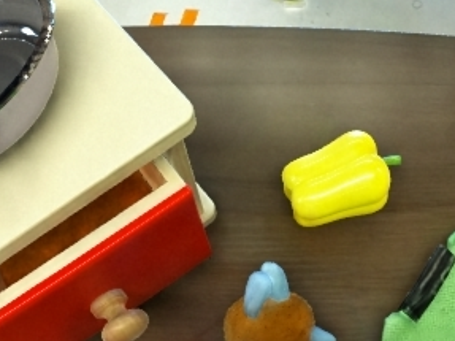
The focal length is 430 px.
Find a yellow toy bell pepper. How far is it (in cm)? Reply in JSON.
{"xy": [347, 162], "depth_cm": 22.7}
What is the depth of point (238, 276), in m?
0.233
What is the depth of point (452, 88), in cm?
30.8
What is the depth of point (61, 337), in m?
0.177
